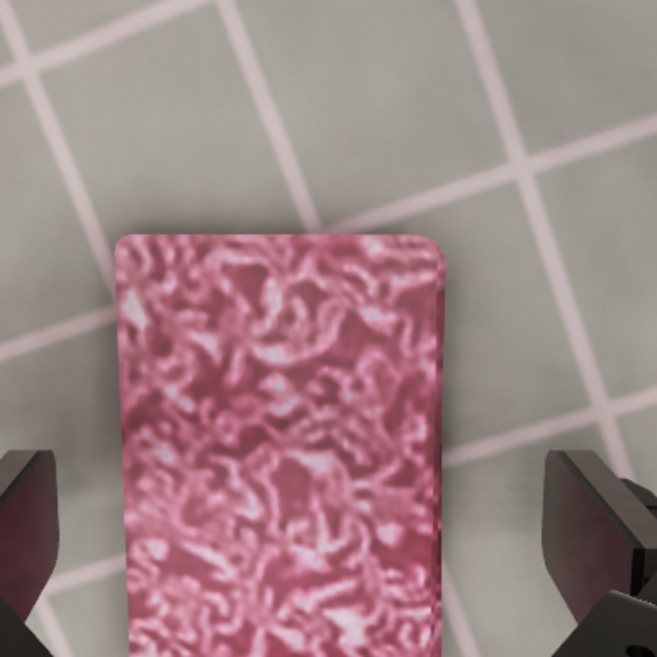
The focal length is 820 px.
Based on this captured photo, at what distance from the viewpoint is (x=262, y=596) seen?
0.16 m

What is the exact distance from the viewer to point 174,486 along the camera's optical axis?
0.502 feet

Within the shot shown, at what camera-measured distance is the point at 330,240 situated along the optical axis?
0.466ft

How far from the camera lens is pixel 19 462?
13.4 cm

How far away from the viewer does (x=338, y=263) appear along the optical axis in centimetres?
14.3

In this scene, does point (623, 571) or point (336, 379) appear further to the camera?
point (336, 379)

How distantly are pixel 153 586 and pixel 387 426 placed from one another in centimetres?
5.4

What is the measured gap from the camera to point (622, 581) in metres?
0.11

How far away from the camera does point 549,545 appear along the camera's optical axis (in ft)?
0.48

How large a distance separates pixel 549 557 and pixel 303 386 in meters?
0.05

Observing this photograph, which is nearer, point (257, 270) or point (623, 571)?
point (623, 571)

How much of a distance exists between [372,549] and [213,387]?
42 millimetres

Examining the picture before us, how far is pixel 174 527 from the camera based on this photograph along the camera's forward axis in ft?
0.51

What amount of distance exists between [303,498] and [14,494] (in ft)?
0.17

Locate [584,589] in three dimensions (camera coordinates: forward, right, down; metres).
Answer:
(0.129, 0.038, 0.039)

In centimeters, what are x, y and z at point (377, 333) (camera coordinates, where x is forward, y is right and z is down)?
(14.5, 0.9, 0.1)
